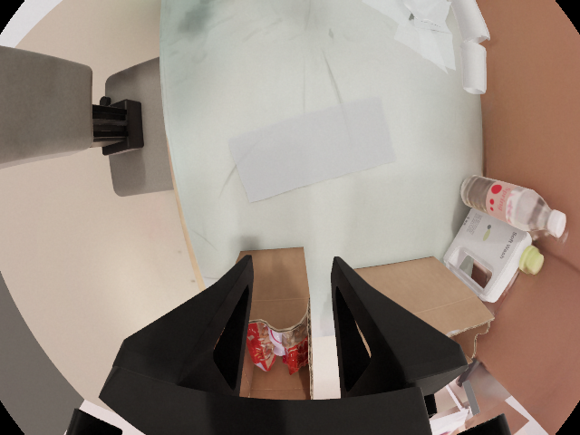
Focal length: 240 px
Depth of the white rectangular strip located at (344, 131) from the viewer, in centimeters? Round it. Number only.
34
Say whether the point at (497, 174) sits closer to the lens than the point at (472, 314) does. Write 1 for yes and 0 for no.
0
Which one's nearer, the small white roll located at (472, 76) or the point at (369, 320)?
point at (369, 320)
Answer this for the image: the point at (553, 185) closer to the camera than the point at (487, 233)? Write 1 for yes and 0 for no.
1
